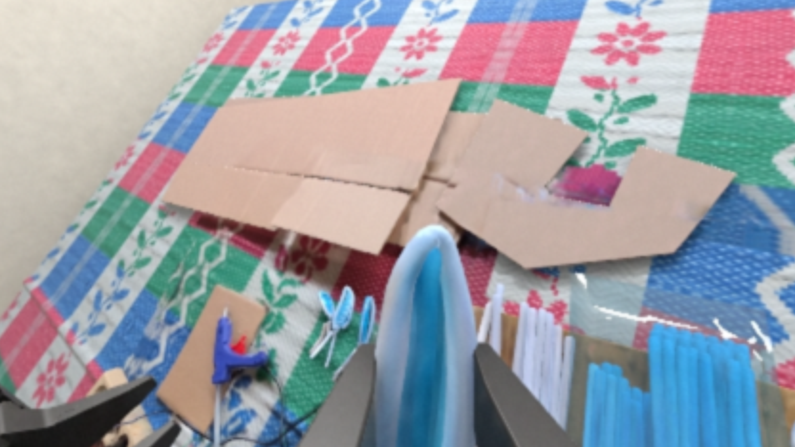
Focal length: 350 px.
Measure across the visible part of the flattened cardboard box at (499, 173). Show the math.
Actual size ≈ 114.0 cm
Edge pixels: (193, 146), (722, 194)
Size in the image = √((722 − 193)² + (194 − 146)²) = 531 px
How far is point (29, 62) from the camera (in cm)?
103.5
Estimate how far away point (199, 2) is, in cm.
139.8
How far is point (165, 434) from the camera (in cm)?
22.1
